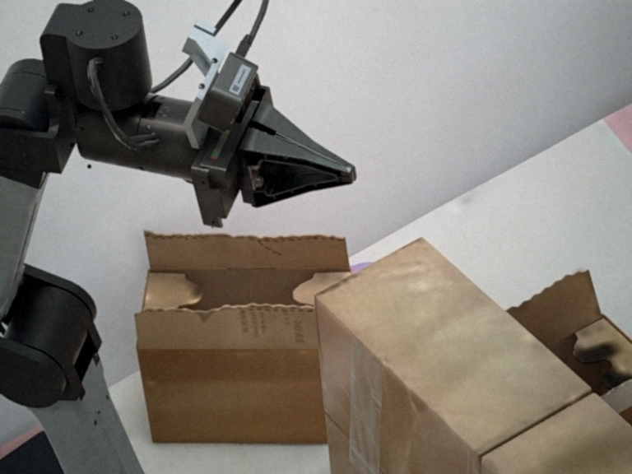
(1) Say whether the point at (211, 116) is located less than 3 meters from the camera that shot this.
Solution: Yes.
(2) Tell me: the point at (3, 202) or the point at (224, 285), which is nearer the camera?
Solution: point at (3, 202)
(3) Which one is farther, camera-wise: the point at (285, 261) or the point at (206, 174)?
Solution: point at (285, 261)
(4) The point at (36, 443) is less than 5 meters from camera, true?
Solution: Yes.
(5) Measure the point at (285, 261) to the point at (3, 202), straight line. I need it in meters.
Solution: 0.56
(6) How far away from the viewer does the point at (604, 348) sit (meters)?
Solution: 2.21
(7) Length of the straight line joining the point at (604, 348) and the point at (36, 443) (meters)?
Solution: 0.57
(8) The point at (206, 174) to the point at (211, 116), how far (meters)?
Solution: 0.05
